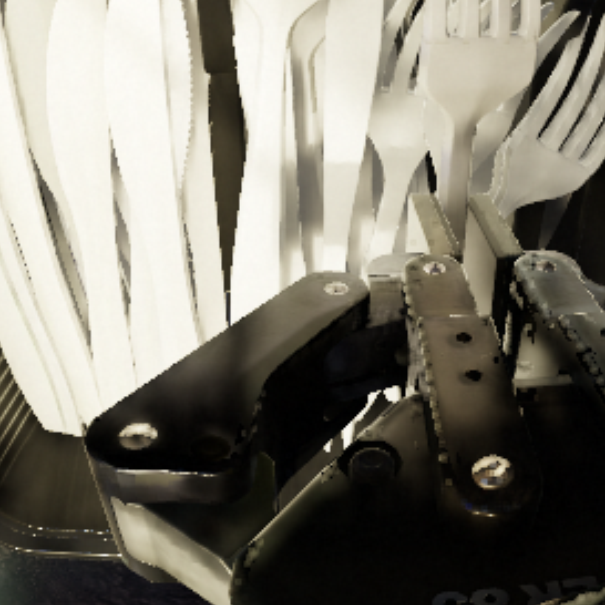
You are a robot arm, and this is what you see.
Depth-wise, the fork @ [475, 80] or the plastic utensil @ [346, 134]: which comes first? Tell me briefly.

The fork, by the look of it.

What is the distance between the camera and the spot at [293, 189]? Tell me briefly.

About 0.174 m from the camera.

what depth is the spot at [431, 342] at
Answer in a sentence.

It's roughly 0.096 m from the lens.

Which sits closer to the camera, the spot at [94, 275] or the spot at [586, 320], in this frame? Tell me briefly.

Going with the spot at [586, 320].

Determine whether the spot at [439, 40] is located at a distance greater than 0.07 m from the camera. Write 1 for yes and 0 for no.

1

